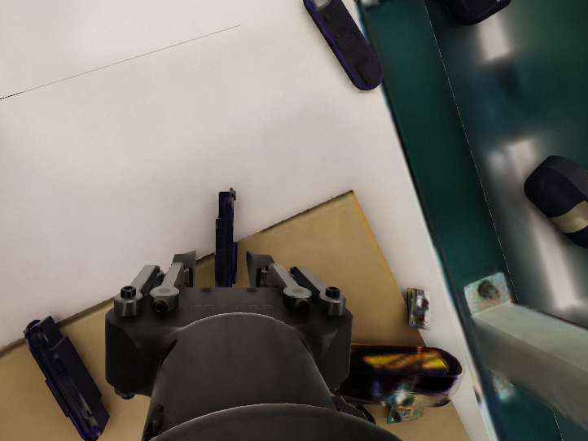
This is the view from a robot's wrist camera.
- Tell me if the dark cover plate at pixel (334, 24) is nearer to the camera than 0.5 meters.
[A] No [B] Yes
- B
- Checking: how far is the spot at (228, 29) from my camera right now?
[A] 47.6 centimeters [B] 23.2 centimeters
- B
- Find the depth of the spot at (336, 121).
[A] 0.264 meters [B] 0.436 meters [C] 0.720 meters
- A
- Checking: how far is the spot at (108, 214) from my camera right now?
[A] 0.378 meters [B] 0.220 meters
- B
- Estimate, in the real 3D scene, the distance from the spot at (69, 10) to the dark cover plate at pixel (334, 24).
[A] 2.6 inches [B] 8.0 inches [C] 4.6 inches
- B
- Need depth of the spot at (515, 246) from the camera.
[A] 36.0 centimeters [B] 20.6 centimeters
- A
